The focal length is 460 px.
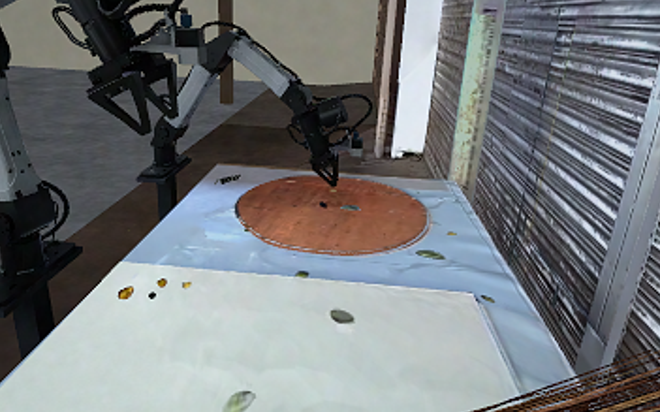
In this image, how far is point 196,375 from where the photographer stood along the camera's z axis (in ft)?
2.033

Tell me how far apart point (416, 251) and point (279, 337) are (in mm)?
408

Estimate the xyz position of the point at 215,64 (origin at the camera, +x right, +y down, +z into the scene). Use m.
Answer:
(-0.295, -0.364, 1.160)

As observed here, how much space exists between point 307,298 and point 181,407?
278 mm

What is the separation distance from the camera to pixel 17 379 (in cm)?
59.4

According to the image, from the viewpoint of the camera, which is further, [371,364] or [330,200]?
[330,200]

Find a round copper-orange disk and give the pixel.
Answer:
(367, 228)

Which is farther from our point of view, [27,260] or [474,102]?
[474,102]

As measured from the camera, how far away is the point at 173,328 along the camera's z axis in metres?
0.703

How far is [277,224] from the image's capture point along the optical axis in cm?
106.1

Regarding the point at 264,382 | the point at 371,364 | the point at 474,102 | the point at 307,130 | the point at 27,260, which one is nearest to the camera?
the point at 264,382

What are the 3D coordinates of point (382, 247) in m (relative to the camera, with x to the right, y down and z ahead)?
(0.112, 0.086, 0.990)

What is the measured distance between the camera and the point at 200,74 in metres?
1.195

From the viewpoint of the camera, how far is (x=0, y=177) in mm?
703

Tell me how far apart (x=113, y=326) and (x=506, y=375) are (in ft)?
1.866

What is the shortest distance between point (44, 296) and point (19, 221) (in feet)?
0.591

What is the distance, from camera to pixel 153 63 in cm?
60.6

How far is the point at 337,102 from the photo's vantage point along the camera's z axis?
1158mm
